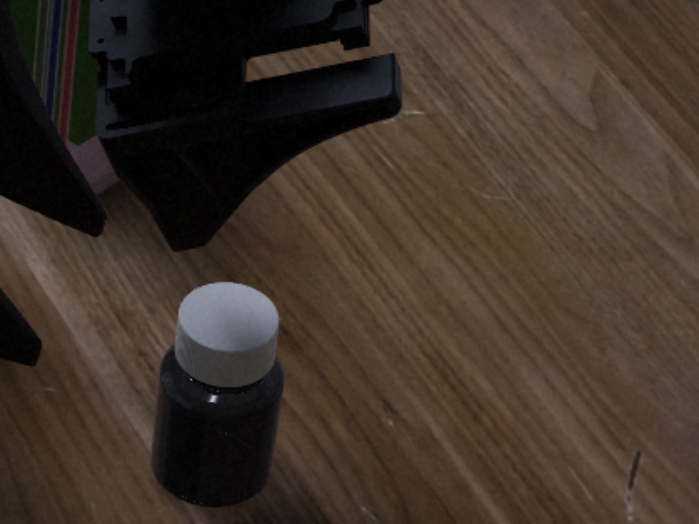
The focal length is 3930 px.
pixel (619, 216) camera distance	163 centimetres
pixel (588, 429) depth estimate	153 centimetres
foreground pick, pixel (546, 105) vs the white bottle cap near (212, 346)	the white bottle cap near (212, 346)
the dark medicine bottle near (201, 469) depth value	146 centimetres
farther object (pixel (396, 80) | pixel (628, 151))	pixel (628, 151)
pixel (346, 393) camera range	153 centimetres
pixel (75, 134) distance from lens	157 centimetres
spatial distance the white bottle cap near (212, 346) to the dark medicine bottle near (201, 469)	6 centimetres
